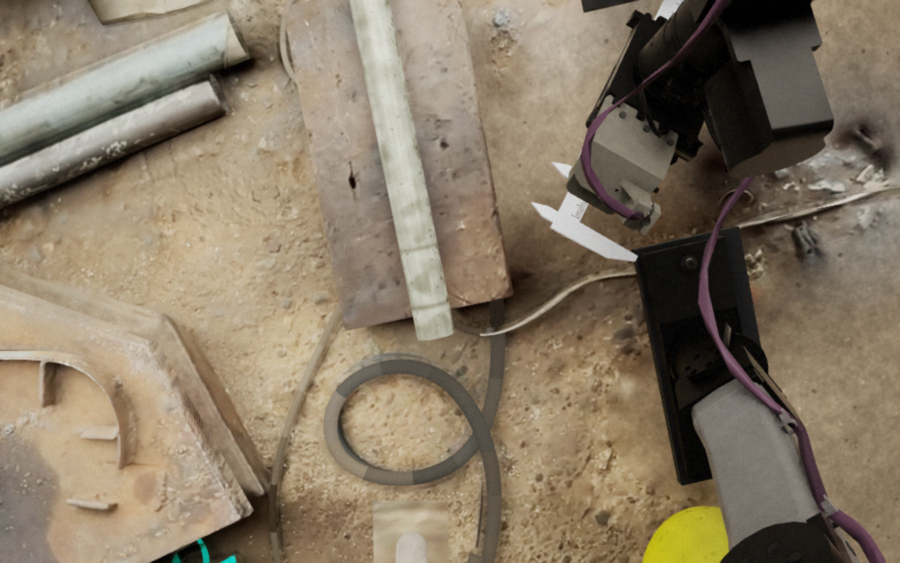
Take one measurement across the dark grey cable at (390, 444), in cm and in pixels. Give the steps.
True size ≈ 16.4 cm
Edge pixels: (326, 443), (494, 447)
Size in the image = √((494 - 326)² + (447 - 443)²) = 168 px
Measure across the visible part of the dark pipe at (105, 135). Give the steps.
True size ≈ 4.0 cm
Edge pixels: (98, 118), (116, 161)
Size in the image = √((116 - 98)² + (161 - 118)²) = 47 px
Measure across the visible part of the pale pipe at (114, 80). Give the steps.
True size ≈ 4.5 cm
Edge pixels: (105, 58), (125, 107)
Size in the image = √((125 - 105)² + (107 - 58)²) = 53 px
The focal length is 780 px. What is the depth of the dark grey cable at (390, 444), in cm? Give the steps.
Depth = focal length · true size / size in the image = 780 · 16.4 / 168 = 76.1 cm
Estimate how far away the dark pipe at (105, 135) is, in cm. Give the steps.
Depth = focal length · true size / size in the image = 780 · 4.0 / 47 = 66.4 cm
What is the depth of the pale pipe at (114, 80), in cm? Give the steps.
Depth = focal length · true size / size in the image = 780 · 4.5 / 53 = 66.2 cm
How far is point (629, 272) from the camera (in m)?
0.753
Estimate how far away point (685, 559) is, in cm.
69.4
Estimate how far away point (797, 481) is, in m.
0.433
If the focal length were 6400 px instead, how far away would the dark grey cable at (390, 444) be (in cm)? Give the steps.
Depth = focal length · true size / size in the image = 6400 · 16.4 / 168 = 624.8 cm
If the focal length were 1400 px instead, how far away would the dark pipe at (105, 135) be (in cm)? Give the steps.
Depth = focal length · true size / size in the image = 1400 · 4.0 / 47 = 119.1 cm
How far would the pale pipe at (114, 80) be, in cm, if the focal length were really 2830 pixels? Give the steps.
Depth = focal length · true size / size in the image = 2830 · 4.5 / 53 = 240.3 cm
